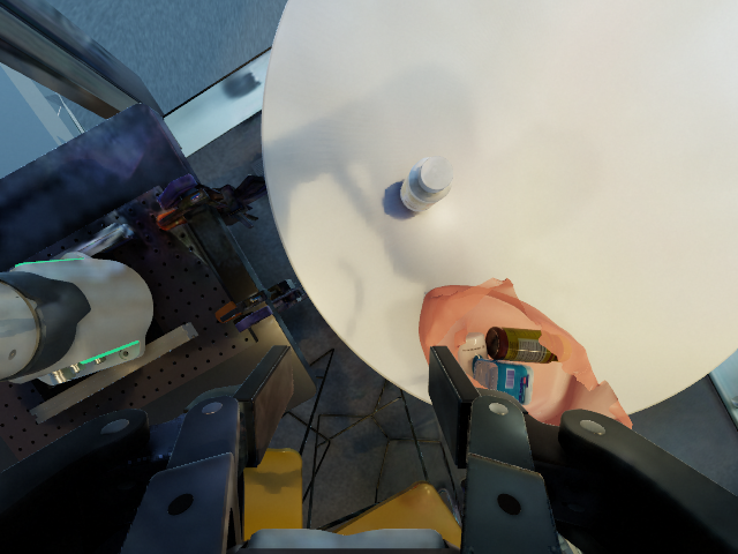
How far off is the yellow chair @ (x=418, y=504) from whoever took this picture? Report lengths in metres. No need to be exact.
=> 0.79 metres.
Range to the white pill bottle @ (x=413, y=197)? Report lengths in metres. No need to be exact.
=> 0.35 metres.
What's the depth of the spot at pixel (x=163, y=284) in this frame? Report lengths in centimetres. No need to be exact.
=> 45 centimetres.
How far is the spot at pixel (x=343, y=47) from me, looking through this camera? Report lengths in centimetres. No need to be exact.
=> 39 centimetres.
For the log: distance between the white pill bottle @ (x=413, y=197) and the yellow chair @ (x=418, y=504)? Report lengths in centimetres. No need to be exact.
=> 89 centimetres.
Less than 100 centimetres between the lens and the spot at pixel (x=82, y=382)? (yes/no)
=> Yes.
